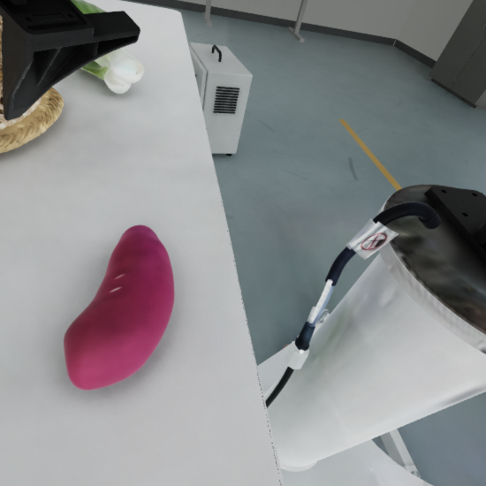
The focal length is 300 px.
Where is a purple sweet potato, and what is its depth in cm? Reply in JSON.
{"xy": [125, 305], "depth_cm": 14.3}
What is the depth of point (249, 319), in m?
1.094
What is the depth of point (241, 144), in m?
1.959
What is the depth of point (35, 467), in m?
0.131
